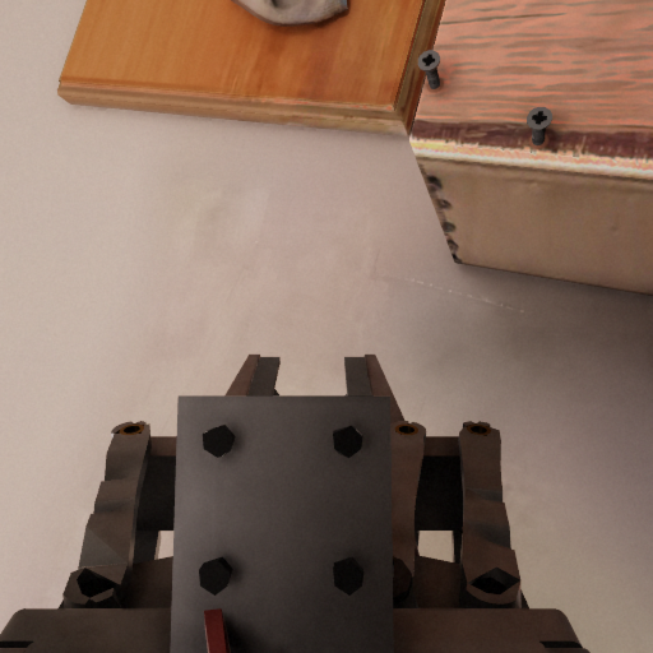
The light wooden box @ (537, 205) has a depth from the camera of 220 millimetres.
In terms of distance to the camera, between the screw @ (541, 121) and point (213, 462) the larger belongs to the screw @ (541, 121).
From the lens, point (463, 66) is about 194 millimetres away.
As the crow flies, the light wooden box @ (537, 205) to the screw @ (541, 121) is 57 millimetres.
